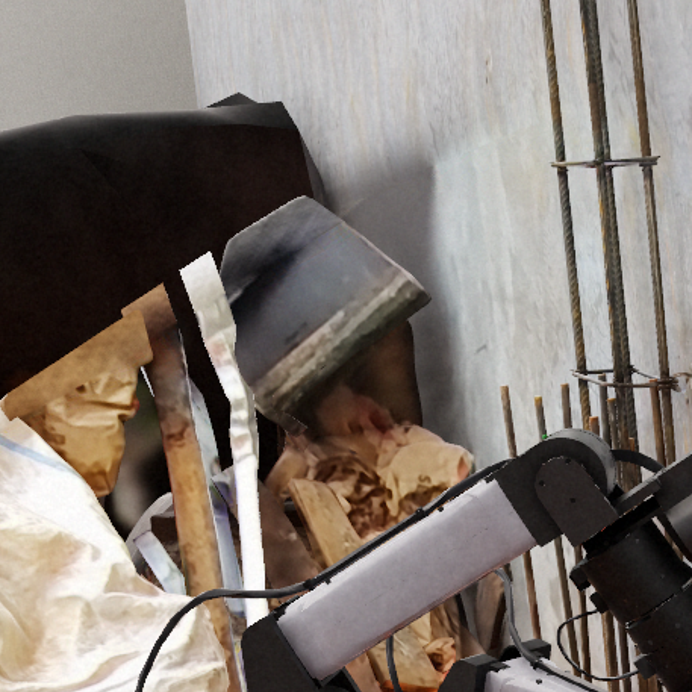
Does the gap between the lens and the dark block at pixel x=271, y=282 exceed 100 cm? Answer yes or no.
Yes
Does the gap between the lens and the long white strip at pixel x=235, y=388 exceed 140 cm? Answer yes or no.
Yes
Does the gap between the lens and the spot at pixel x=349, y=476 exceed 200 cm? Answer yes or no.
Yes
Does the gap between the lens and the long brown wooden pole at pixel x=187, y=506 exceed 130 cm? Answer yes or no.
Yes
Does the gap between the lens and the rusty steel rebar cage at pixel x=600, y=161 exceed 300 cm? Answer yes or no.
No
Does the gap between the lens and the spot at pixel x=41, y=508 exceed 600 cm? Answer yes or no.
No
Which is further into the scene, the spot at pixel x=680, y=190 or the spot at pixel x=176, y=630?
spot at pixel x=176, y=630
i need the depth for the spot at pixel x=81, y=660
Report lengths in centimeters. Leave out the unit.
254
